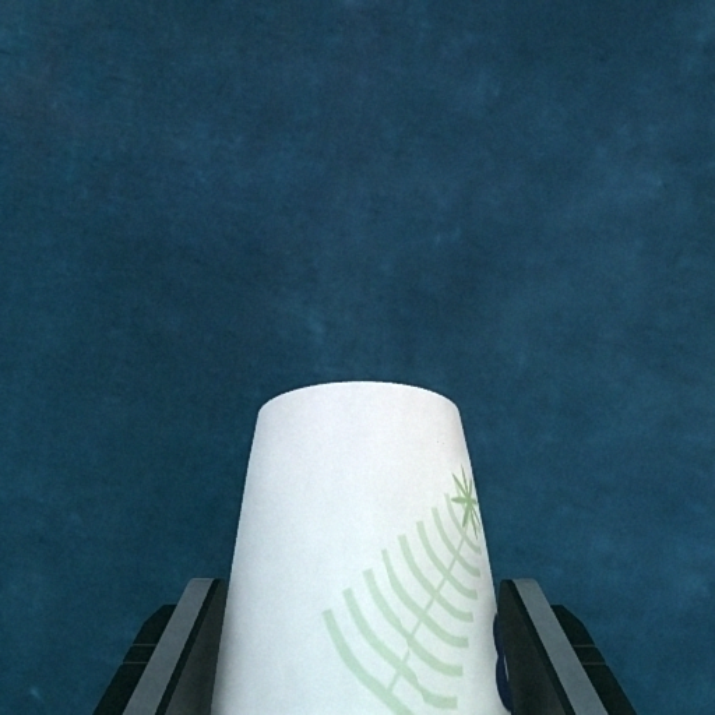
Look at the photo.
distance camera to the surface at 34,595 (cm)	21
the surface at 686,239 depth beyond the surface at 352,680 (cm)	11
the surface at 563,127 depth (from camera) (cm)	19
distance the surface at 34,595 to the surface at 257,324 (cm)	15
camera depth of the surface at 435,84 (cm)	18
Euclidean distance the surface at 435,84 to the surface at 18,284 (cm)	18
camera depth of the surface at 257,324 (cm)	19
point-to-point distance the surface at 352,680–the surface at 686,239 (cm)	19
